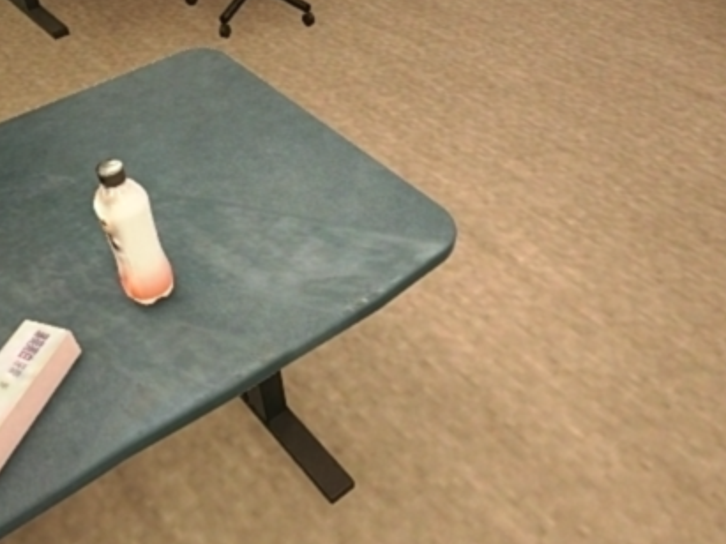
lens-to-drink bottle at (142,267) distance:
84 cm
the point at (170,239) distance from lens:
98 cm
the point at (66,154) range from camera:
113 cm
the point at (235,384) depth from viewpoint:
81 cm
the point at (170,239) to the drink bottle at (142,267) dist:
15 cm
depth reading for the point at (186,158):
112 cm
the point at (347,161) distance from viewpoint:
111 cm
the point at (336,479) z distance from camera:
149 cm
